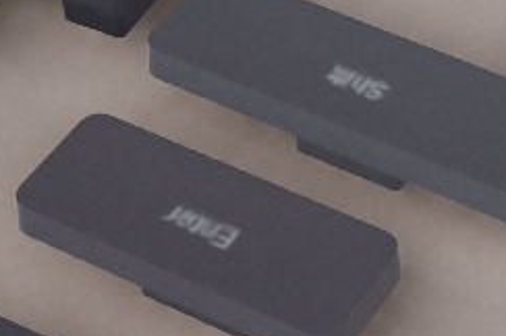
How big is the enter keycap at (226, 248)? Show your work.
Real span ~ 4.0 cm
Endpoints: (35, 168), (377, 311)
Span in pixels = sqrt((377 - 35)**2 + (311 - 168)**2) = 371 px
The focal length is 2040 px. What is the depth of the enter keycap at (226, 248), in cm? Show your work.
Depth = focal length * real span / span in pixels = 2040 * 4.0 / 371 = 22.0 cm
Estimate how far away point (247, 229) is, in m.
0.210
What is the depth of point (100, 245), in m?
0.209
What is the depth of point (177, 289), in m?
0.207
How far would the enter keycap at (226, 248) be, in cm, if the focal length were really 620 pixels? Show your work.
Depth = focal length * real span / span in pixels = 620 * 4.0 / 371 = 6.7 cm
